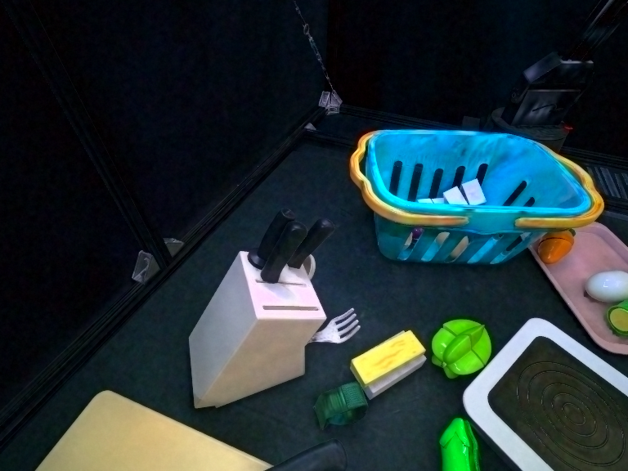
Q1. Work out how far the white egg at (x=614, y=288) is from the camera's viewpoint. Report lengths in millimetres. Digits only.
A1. 362

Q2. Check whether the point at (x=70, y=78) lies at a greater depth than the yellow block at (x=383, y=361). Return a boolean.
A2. false

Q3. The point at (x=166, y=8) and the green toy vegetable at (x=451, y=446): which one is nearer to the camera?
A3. green toy vegetable at (x=451, y=446)

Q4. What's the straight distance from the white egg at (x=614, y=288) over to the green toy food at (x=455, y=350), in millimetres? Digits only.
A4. 240

